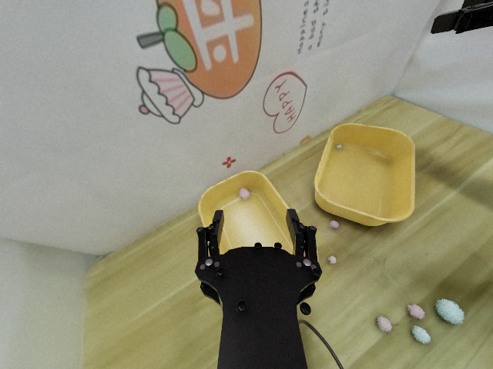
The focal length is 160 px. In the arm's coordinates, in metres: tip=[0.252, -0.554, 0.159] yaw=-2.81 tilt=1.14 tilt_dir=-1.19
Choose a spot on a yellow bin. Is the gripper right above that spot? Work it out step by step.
Yellow bin: at (350, 192)
Spot straight below the gripper: (265, 248)
Error right in the image ~ 0.207 m
Error up in the image ~ 0.117 m
Image right, in the arm's axes = (cos(yaw), sin(yaw)) = (cos(-2.81), sin(-2.81)) = (-0.946, -0.326)
Image up, in the arm's axes = (-sin(yaw), cos(yaw)) = (0.326, -0.946)
Move = error right * image right + error up * image up = 0.207 * (-0.946, -0.326) + 0.117 * (0.326, -0.946) = (-0.158, -0.178) m
Target = tip + move = (0.252, -0.554) + (-0.158, -0.178) = (0.094, -0.732) m
Length of the move = sqrt((-0.158)**2 + (-0.178)**2) = 0.238 m
Lined up (within 0.02 m)? 0.238 >= 0.02, so no
